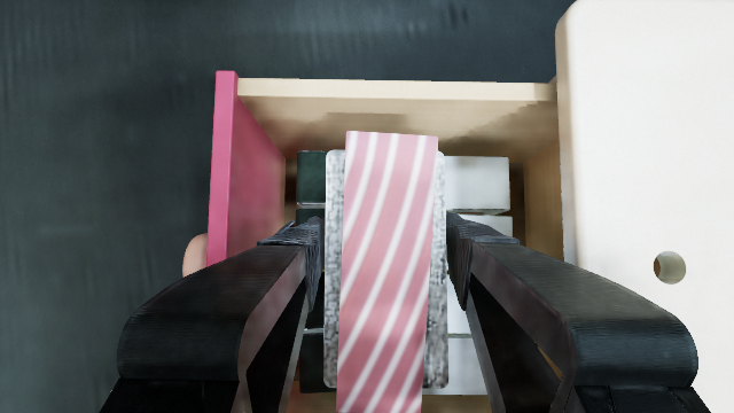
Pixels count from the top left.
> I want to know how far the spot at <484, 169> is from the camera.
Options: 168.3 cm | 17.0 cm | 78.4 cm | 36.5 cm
17.0 cm
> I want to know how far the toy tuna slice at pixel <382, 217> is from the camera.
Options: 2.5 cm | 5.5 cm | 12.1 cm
12.1 cm
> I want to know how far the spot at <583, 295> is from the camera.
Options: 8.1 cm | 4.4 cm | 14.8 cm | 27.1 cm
8.1 cm
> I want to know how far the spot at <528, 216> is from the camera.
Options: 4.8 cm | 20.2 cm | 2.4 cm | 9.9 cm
20.2 cm
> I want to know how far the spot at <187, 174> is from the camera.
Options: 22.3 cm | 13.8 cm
22.3 cm
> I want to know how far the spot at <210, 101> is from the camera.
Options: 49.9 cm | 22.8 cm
22.8 cm
